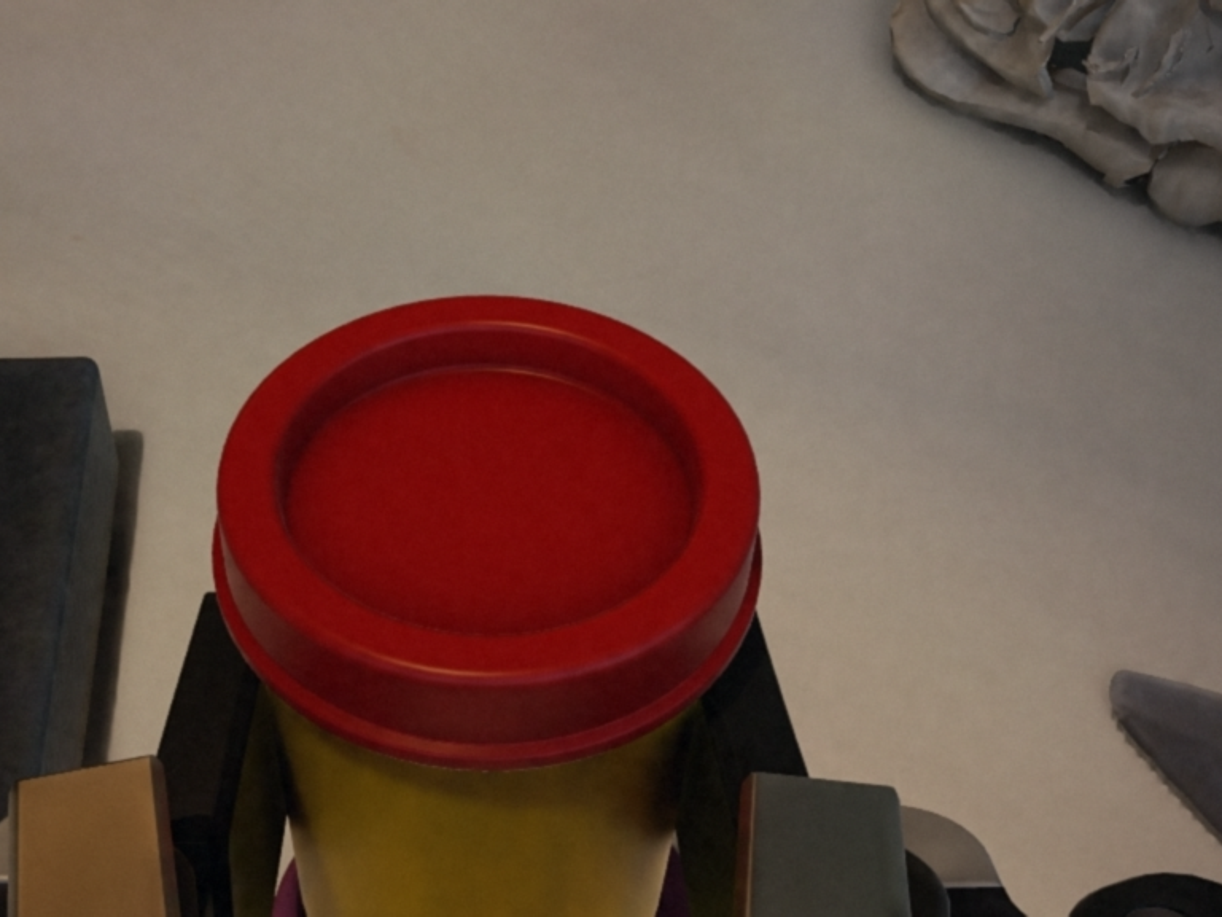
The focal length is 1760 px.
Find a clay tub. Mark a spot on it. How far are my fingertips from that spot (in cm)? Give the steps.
Where the fingertips would meet: at (484, 681), depth ≈ 16.2 cm
Clay tub: at (471, 476), depth ≈ 14.1 cm
Ahead = object depth - fingertip depth = 14.1 - 16.2 = -2.1 cm
Right of the fingertips ≈ -0.1 cm
Down from the fingertips ≈ -1.9 cm
Straight-line distance = √(ahead² + right² + down²) = √((-2.1)² + (-0.1)² + (-1.9)²) = 2.8 cm
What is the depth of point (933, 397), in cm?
33.0
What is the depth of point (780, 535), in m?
0.305
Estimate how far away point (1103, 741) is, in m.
0.275
